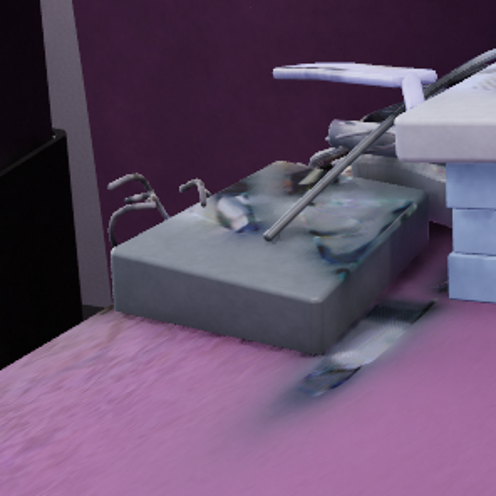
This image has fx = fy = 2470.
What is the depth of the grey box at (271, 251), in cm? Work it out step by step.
Actual size ≈ 12.7 cm
Endpoints: (154, 227), (395, 278)
Size in pixels = sqrt((395 - 154)^2 + (278 - 227)^2) = 246 px
Distance from the camera = focal length * actual size / size in pixels = 2470 * 12.7 / 246 = 127.5 cm
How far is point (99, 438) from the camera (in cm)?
114.6
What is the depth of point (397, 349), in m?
1.210
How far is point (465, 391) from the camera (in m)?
1.160
